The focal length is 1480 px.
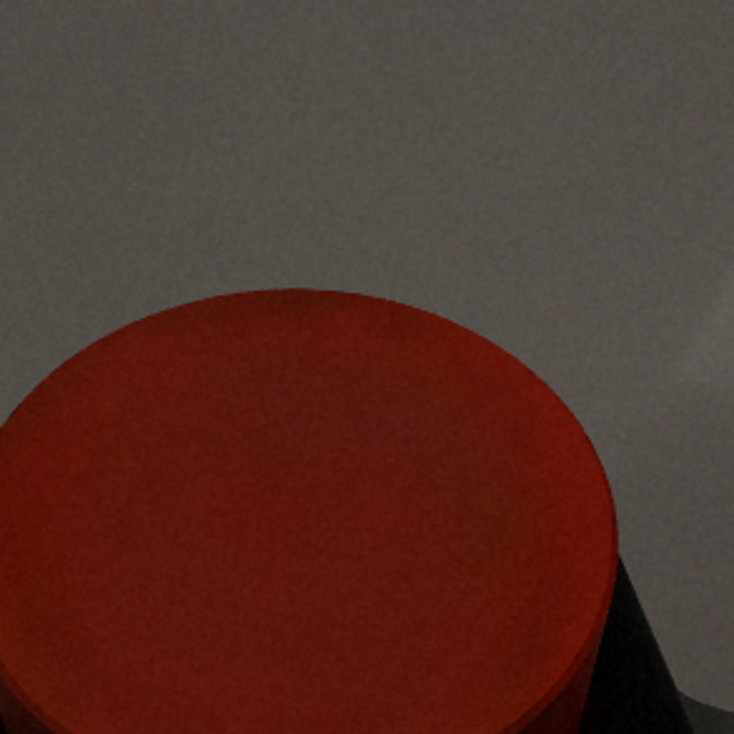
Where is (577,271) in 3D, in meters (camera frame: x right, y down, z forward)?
(0.041, -0.019, 0.293)

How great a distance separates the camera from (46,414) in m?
0.108

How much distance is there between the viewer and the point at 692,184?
1.029 ft

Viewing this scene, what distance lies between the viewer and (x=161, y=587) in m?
0.097

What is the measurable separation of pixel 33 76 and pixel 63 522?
0.259 meters

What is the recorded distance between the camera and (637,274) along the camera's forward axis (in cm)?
29.3

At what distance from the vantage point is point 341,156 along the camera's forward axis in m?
0.320

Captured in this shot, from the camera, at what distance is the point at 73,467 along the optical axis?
0.104 m

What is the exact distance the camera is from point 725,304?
0.287m

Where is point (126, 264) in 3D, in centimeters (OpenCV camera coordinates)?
(-4.8, -2.0, 29.4)

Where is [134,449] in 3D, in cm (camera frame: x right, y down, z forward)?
(-1.7, 0.6, 10.5)

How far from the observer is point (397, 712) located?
9.1cm

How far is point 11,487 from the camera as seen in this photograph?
0.103m

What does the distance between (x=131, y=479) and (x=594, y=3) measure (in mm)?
287
